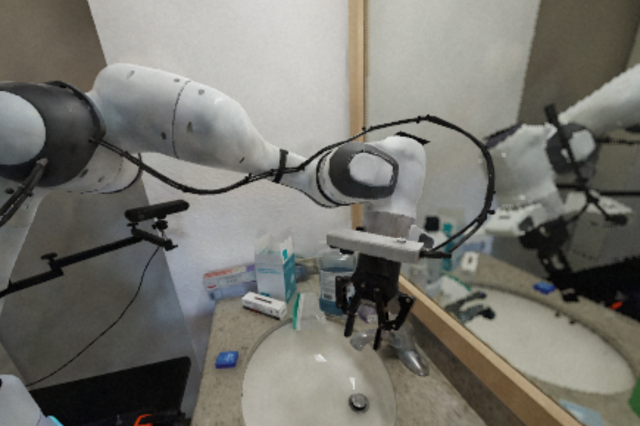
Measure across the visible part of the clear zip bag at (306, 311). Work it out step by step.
Real size ≈ 10.1 cm
Opposite edges: (292, 311), (323, 311)
Apparent size = 323 - 292 = 31 px
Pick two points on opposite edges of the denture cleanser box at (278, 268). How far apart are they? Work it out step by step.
Real size ≈ 14.1 cm
Opposite edges: (255, 270), (295, 267)
Apparent size = sqrt((295 - 255)^2 + (270 - 267)^2) = 40 px
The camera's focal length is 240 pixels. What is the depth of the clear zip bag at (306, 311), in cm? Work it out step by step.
Depth = focal length * real size / apparent size = 240 * 10.1 / 31 = 78.2 cm
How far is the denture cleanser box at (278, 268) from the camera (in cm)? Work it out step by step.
Depth = focal length * real size / apparent size = 240 * 14.1 / 40 = 84.6 cm
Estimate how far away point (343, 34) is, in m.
0.78
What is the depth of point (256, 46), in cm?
74.5
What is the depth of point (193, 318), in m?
0.99
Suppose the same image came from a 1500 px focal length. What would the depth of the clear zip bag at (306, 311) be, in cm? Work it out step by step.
Depth = focal length * real size / apparent size = 1500 * 10.1 / 31 = 488.7 cm
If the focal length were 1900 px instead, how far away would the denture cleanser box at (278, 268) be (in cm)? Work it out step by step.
Depth = focal length * real size / apparent size = 1900 * 14.1 / 40 = 669.8 cm
